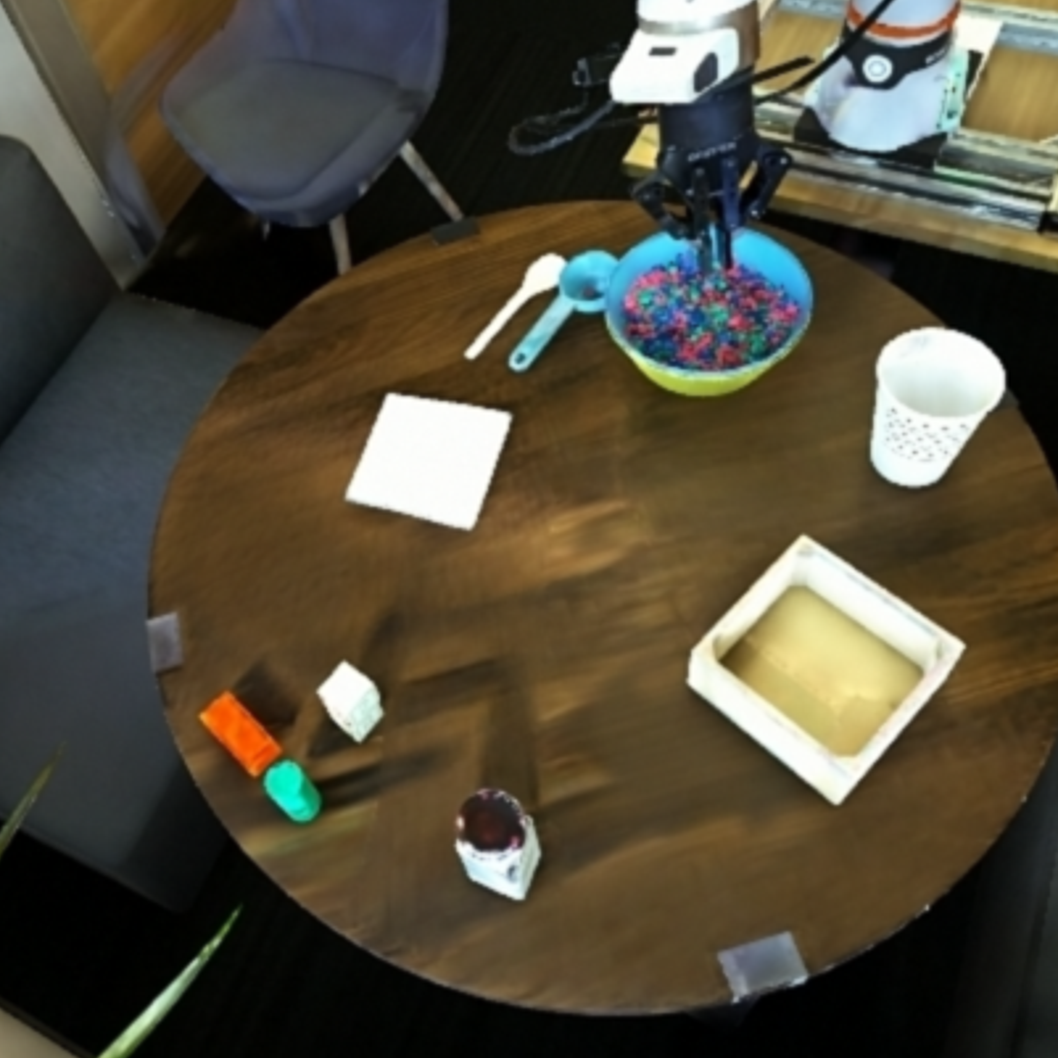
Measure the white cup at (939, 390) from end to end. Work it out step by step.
True size ≈ 12.5 cm
Opposite edges: (933, 482), (943, 330)
Size in pixels = √((943 − 933)² + (482 − 330)²) = 152 px
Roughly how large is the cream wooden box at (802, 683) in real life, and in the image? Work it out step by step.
True size ≈ 14.1 cm
Opposite edges: (757, 739), (881, 588)
Size in pixels = √((881 − 757)² + (739 − 588)²) = 195 px
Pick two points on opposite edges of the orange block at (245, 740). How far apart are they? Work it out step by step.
True size ≈ 6.4 cm
Opposite edges: (212, 704), (268, 764)
Size in pixels = √((268 − 212)² + (764 − 704)²) = 82 px
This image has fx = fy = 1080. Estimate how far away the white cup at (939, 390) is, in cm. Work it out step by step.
Depth = focal length × true size / size in pixels = 1080 × 12.5 / 152 = 88.8 cm
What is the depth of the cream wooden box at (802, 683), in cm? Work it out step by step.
Depth = focal length × true size / size in pixels = 1080 × 14.1 / 195 = 78.1 cm
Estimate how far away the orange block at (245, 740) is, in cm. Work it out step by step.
Depth = focal length × true size / size in pixels = 1080 × 6.4 / 82 = 84.3 cm
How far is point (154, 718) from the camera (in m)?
1.627
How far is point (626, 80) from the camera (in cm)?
79.1
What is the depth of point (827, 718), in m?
0.792
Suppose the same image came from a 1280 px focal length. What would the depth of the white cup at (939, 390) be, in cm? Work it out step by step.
Depth = focal length × true size / size in pixels = 1280 × 12.5 / 152 = 105.3 cm
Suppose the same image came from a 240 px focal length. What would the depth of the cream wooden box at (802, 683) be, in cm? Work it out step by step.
Depth = focal length × true size / size in pixels = 240 × 14.1 / 195 = 17.4 cm
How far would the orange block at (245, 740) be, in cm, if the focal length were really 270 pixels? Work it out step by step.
Depth = focal length × true size / size in pixels = 270 × 6.4 / 82 = 21.1 cm
